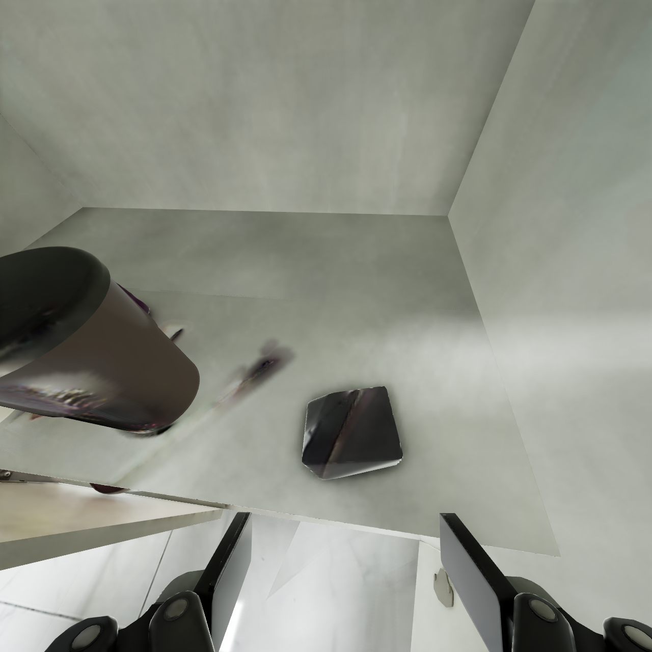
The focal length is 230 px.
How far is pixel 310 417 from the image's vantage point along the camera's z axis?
0.203 metres

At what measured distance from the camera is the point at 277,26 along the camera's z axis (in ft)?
0.850

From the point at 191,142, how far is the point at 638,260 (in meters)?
0.511

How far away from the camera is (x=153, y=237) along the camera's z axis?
402 mm

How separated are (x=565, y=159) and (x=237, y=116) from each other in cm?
38.2

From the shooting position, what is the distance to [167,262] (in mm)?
360

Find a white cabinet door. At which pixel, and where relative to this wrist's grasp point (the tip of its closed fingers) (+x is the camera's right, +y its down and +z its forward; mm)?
(80,516), offset (-260, 98, 119)

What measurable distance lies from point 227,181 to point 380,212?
272 millimetres

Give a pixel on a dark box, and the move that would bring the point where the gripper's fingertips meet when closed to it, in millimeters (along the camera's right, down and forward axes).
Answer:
[335,441], offset (-1, -5, 64)

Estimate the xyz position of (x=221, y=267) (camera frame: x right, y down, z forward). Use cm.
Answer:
(-15.6, -8.8, 34.7)

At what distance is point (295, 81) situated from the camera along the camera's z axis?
292 mm

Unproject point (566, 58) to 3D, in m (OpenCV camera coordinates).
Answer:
(0.192, -0.213, 0.185)

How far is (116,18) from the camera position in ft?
0.879

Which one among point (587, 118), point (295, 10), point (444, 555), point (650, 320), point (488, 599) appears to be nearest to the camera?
point (488, 599)

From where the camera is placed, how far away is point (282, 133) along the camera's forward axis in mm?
337

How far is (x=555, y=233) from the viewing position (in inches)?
7.18

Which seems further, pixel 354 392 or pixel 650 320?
pixel 354 392

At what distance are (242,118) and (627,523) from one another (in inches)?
20.78

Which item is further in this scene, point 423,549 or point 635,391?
point 423,549
